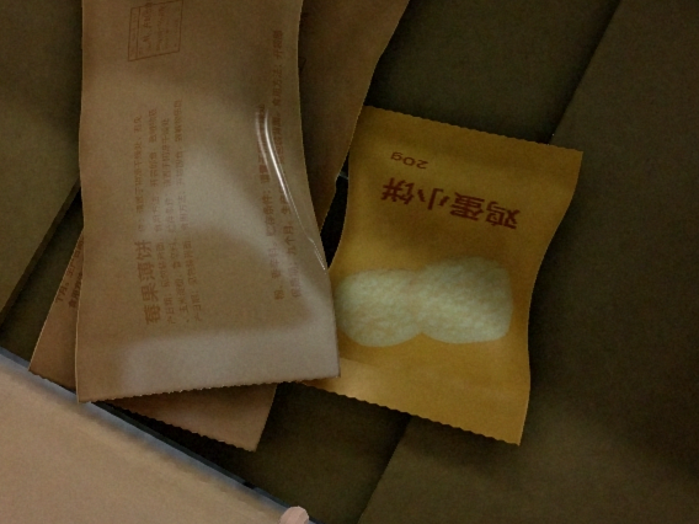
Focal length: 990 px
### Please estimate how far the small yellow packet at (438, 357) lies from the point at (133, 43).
100 mm.

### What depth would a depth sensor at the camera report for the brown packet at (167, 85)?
222 mm.

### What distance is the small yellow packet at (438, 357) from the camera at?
221 mm.

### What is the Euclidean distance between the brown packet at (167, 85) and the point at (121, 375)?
66 mm.

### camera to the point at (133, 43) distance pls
228 mm.

